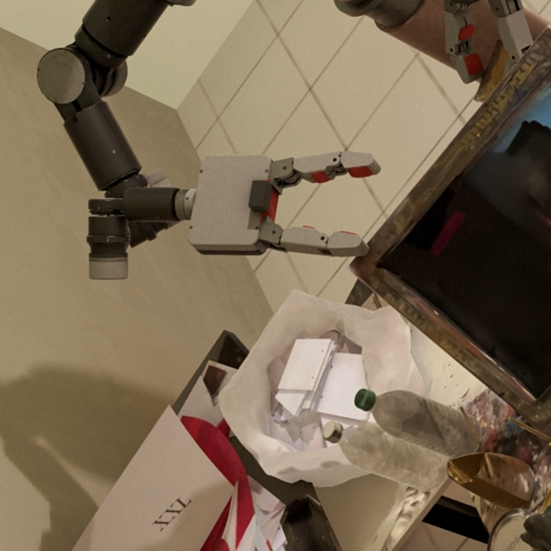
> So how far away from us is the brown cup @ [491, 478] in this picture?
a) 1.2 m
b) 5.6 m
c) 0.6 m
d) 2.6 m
d)
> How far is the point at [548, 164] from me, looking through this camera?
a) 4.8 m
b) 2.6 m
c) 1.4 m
b)
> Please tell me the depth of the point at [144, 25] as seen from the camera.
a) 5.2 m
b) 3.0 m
b)
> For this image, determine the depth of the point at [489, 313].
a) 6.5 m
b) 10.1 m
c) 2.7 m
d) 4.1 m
c)
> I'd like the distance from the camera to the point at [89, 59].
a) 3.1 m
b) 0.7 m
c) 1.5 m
a)
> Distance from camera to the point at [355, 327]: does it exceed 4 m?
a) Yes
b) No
b)
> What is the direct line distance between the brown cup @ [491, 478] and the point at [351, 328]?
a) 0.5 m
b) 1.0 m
a)
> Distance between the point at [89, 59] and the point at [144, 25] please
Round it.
0.1 m
